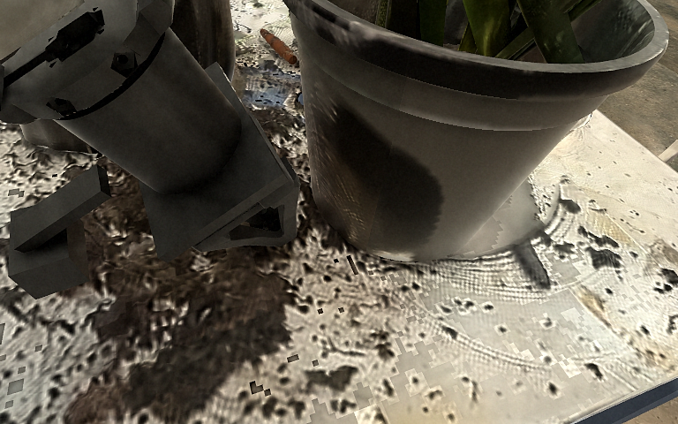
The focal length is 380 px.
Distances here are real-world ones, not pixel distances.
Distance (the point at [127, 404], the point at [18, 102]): 0.15 meters.
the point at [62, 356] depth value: 0.21 meters.
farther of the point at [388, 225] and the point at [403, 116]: The point at [388, 225].
